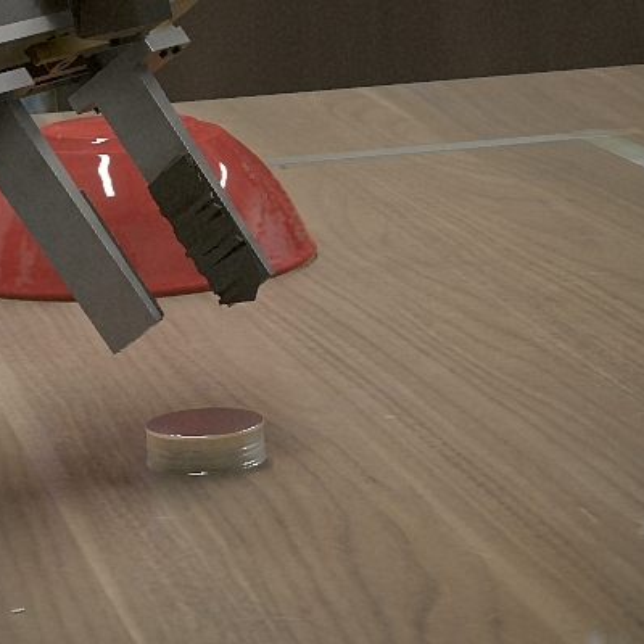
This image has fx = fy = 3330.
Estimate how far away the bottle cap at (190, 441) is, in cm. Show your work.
Real span ≈ 3.6 cm
Edges: (148, 441), (264, 441)
Span in pixels = 264 - 148 = 116 px
Depth = focal length × real span / span in pixels = 3330 × 3.6 / 116 = 103.3 cm
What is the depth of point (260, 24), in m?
3.009
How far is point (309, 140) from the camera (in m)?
1.668
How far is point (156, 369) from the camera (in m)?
1.191
